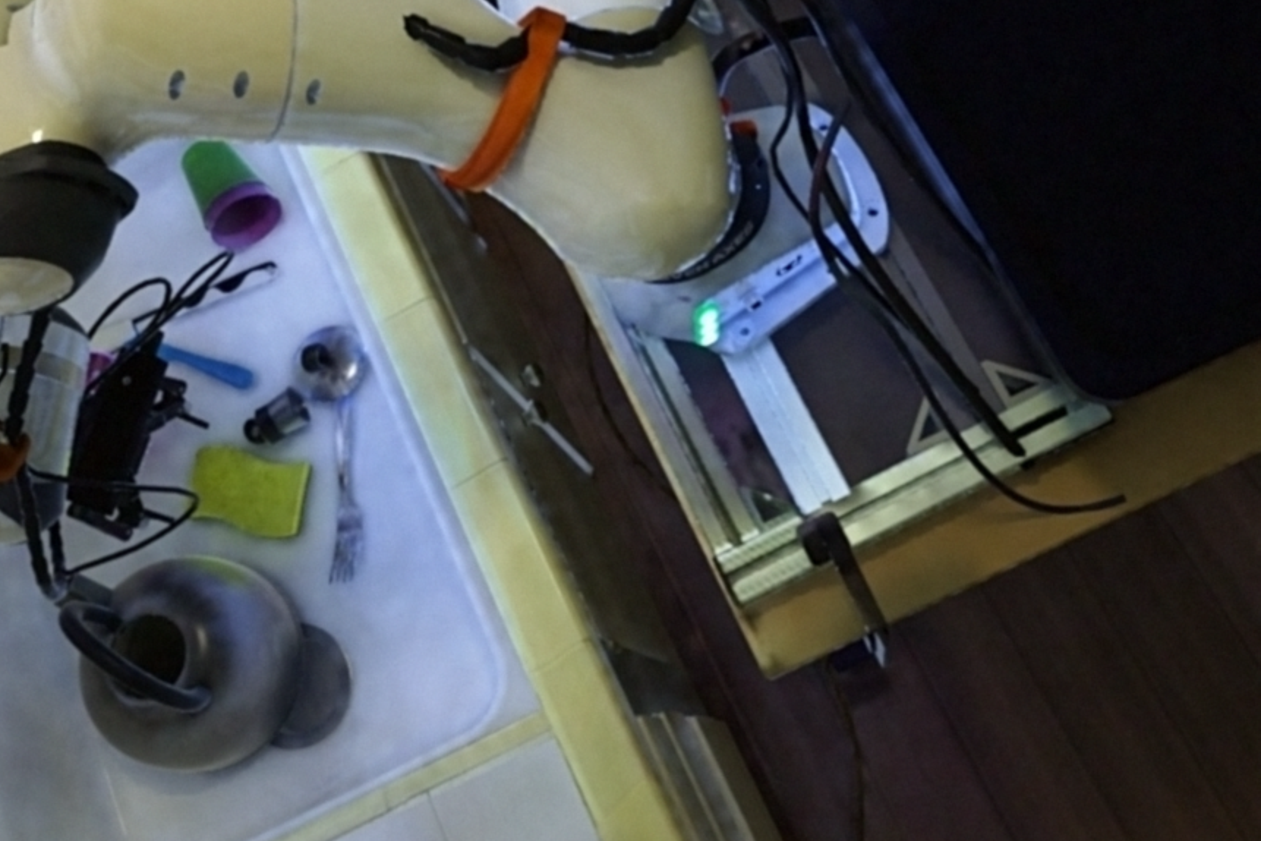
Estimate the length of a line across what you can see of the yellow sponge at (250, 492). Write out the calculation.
True size: about 11.7 cm
Opposite edges: (190, 480), (304, 503)
Size in the image = sqrt((304 - 190)^2 + (503 - 480)^2) = 116 px
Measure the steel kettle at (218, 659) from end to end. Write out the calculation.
True size: about 19.8 cm
Opposite edges: (79, 683), (302, 646)
Size in the image = sqrt((302 - 79)^2 + (683 - 646)^2) = 226 px
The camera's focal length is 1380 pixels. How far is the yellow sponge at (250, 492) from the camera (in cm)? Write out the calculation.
Distance = focal length * true size / size in the image = 1380 * 11.7 / 116 = 139.2 cm
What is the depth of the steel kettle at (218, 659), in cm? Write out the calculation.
Distance = focal length * true size / size in the image = 1380 * 19.8 / 226 = 120.9 cm
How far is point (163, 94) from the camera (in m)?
0.628
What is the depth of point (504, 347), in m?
1.572
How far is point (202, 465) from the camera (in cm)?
134.5
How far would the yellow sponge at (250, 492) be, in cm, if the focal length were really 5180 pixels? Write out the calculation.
Distance = focal length * true size / size in the image = 5180 * 11.7 / 116 = 522.5 cm
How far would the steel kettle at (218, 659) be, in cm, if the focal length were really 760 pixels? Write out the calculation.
Distance = focal length * true size / size in the image = 760 * 19.8 / 226 = 66.6 cm
